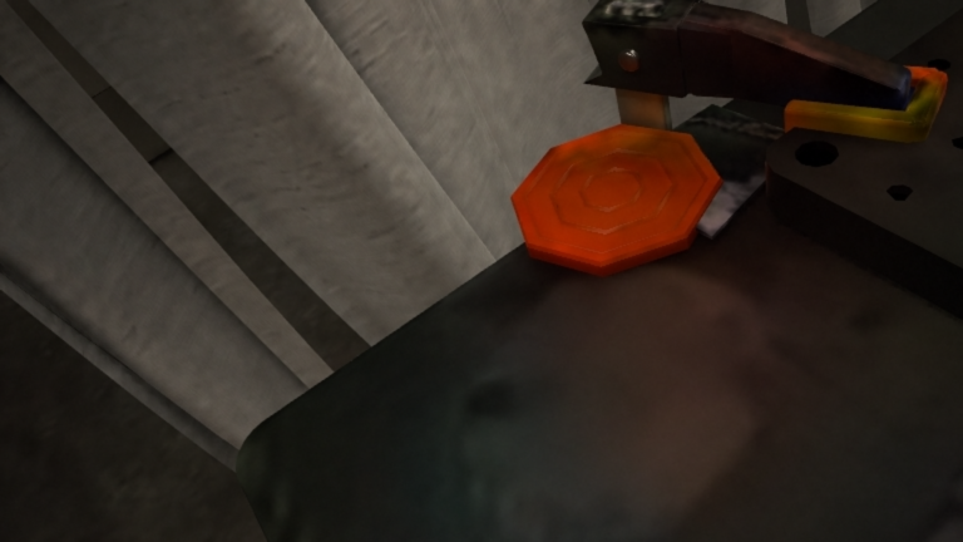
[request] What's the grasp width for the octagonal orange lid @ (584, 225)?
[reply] 63 mm
